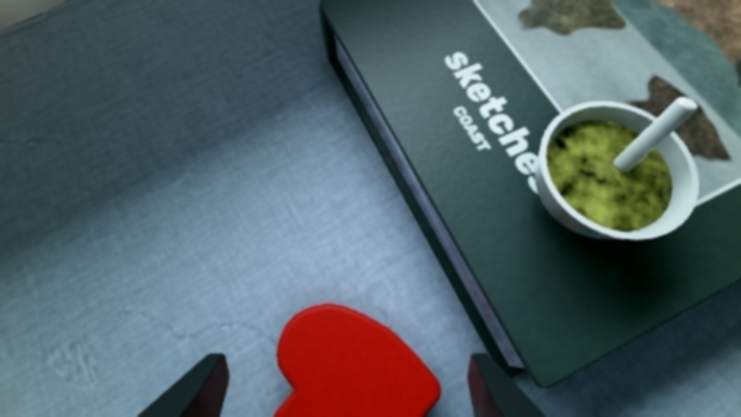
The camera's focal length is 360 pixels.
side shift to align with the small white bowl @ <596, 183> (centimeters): right: 7
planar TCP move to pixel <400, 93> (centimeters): right: 2 / up: 7
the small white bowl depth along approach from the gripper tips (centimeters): 2
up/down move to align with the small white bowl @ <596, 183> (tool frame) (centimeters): up: 5
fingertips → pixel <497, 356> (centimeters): 6
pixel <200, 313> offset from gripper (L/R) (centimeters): left: 6
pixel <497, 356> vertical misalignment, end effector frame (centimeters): down: 2
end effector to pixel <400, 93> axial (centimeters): 7
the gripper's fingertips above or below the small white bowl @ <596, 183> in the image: below
